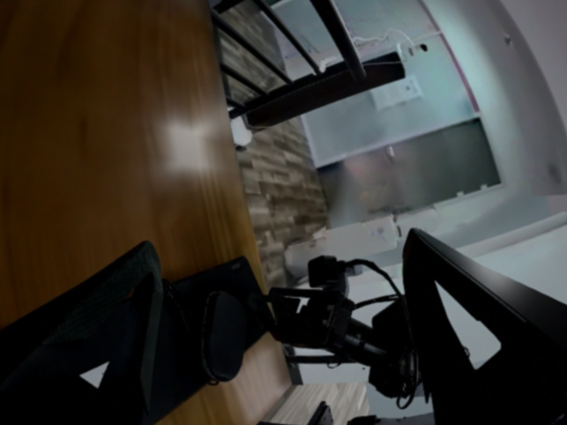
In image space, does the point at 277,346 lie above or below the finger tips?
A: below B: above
A
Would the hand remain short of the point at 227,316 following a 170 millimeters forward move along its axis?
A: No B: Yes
A
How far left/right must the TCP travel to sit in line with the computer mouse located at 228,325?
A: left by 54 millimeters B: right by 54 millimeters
A
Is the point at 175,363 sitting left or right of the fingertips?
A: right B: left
B
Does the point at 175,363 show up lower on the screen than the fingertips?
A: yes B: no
A
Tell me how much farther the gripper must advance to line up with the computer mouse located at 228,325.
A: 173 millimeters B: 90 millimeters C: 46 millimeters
B
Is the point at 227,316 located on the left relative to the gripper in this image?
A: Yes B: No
A
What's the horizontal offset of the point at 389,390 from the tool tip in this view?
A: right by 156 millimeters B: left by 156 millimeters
A
